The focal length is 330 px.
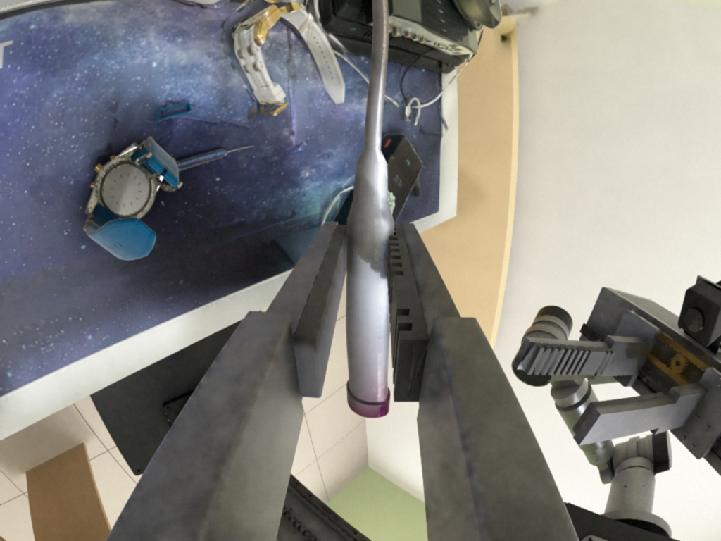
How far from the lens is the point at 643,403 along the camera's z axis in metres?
0.08

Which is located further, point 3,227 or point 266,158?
point 266,158

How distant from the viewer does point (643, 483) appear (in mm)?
291

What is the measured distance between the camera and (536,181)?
898 mm

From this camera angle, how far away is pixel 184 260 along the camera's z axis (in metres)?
0.27

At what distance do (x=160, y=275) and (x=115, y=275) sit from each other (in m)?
0.04

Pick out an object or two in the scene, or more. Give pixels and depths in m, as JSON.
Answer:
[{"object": "long silver cylinder", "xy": [373, 315], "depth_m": 0.088}, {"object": "white strap watch", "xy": [259, 79], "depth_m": 0.244}, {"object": "blue strap watch", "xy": [134, 187], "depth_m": 0.203}]

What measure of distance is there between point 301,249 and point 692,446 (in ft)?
1.24

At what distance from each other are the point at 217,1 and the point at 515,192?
0.98 meters

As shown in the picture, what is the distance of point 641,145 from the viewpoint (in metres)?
0.63

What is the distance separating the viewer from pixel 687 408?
0.08 m

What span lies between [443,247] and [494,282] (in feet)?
0.74

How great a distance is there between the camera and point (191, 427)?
2.3 cm

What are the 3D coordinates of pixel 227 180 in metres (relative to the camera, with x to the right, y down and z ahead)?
(-0.122, -0.082, 0.279)

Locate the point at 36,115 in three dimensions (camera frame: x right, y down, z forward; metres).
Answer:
(-0.233, -0.111, 0.137)

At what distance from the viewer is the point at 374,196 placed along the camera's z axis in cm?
7.9

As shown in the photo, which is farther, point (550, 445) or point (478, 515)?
point (550, 445)

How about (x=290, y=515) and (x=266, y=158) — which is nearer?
(x=266, y=158)
